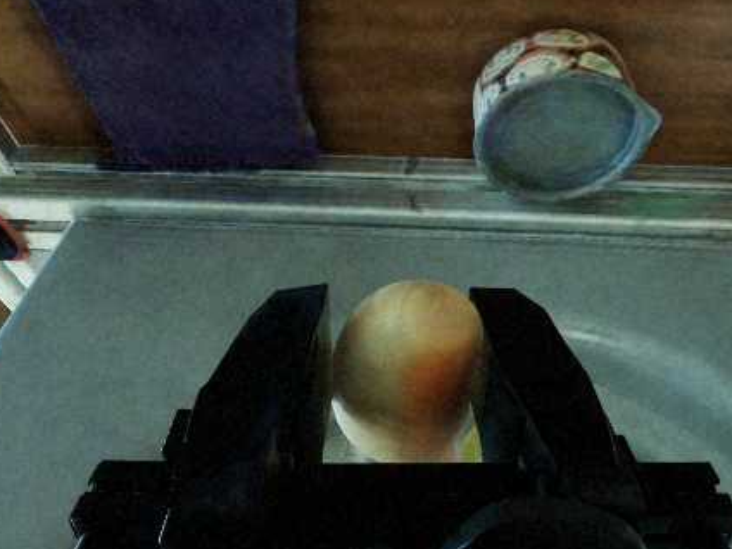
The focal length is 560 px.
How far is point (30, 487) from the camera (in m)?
0.181
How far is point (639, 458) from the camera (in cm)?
21.7
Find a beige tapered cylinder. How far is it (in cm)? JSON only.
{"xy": [410, 347], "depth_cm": 10.2}
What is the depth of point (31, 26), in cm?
23.8
